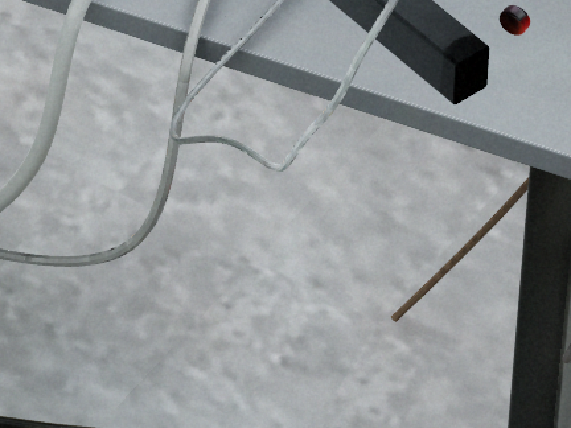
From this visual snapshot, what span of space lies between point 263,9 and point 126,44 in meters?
1.074

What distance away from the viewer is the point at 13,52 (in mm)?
2945

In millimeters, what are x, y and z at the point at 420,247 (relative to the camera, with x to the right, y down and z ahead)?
(101, 25, 2807)

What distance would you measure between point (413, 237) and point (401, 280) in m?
0.045

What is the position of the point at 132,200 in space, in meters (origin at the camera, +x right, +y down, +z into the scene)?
(-0.115, -0.010, 2.838)

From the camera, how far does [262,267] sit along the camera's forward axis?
9.162 ft

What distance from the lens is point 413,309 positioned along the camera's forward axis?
2765 mm

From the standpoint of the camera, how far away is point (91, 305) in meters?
2.765

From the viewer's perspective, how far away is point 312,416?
2695mm

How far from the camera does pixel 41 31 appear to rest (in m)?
2.961

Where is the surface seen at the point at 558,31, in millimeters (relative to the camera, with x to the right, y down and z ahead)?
(135, -91, 1876)

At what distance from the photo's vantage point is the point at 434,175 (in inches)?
112.53

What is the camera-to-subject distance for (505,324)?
108.53 inches

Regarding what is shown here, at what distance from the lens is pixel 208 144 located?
9.443ft
